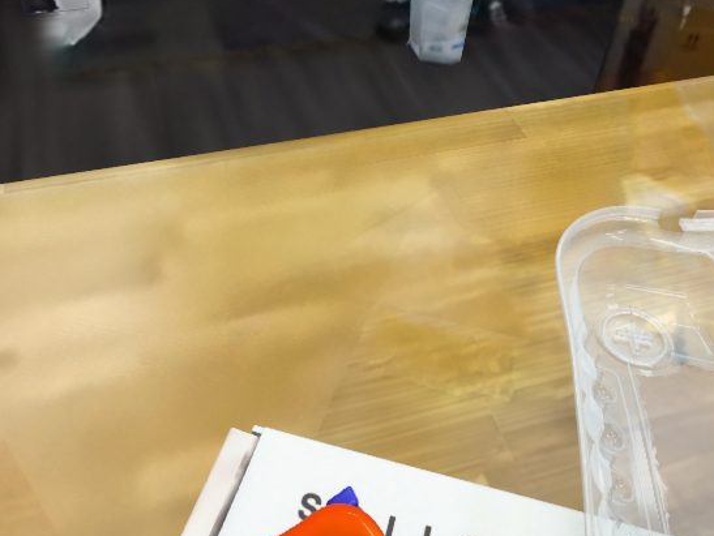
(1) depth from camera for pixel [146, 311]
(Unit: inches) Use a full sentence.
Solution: The picture puts pixel [146, 311] at a depth of 17.4 inches.
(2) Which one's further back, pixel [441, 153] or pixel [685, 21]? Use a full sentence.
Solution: Of pixel [441, 153] and pixel [685, 21], the more remote from the camera is pixel [685, 21].
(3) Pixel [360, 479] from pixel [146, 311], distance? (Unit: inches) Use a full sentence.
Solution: The segment joining pixel [360, 479] and pixel [146, 311] has a length of 9.0 inches.
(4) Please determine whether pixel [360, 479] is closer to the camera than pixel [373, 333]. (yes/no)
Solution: Yes.
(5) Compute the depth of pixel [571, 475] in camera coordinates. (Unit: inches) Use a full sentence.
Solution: The camera sees pixel [571, 475] at a depth of 15.1 inches.
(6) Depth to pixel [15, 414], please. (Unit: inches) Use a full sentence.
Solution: From the viewpoint of this photo, pixel [15, 414] is 15.4 inches away.
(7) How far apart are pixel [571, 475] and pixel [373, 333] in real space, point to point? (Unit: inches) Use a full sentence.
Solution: The distance from pixel [571, 475] to pixel [373, 333] is 5.3 inches.
